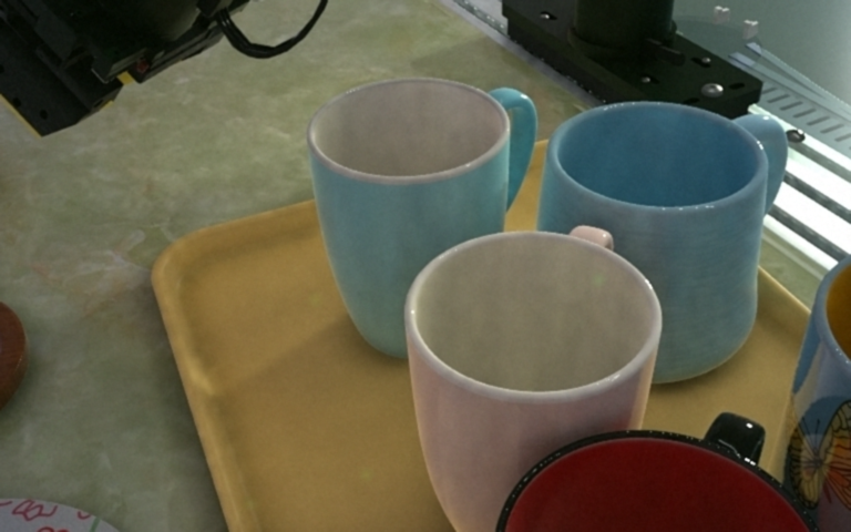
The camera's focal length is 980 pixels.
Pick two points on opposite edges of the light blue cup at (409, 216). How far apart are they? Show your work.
Real span ≈ 12.3 cm
Endpoints: (390, 355), (429, 77)
Span in the image = sqrt((429 - 390)^2 + (355 - 77)^2) = 281 px
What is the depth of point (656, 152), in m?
0.45
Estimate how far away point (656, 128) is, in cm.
44.0
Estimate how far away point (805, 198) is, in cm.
53.8
